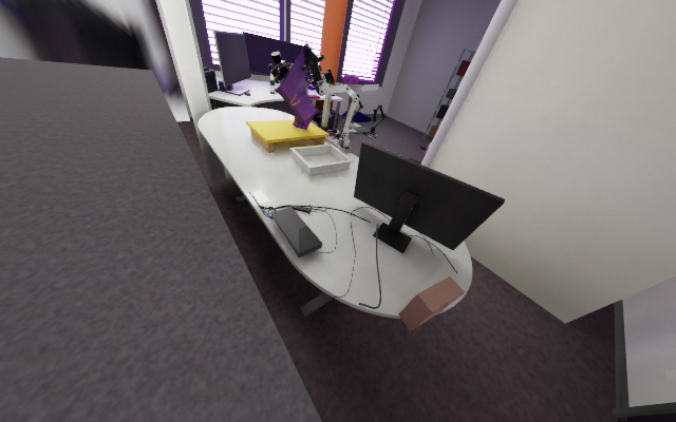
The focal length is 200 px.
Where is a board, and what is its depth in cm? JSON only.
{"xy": [266, 134], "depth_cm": 137.6}
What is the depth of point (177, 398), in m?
0.937
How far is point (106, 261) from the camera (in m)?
1.355
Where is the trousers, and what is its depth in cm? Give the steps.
Position in the image: (299, 102)
Opposite edges: (274, 90), (306, 85)
Span in the image = √((306 - 274)² + (90 - 85)²) = 32 px
Real span ≈ 22.5 cm
Distance from the camera = focal length × real span / span in the image = 200 × 22.5 / 32 = 140.6 cm
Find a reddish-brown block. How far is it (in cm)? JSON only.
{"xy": [433, 294], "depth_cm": 58.7}
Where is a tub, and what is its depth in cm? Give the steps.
Position in the image: (316, 155)
Opposite edges: (296, 162), (348, 156)
Span in the image = √((348 - 296)² + (162 - 156)²) = 52 px
Real span ≈ 36.5 cm
Distance from the camera = focal length × real span / span in the image = 200 × 36.5 / 52 = 140.4 cm
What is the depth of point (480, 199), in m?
0.682
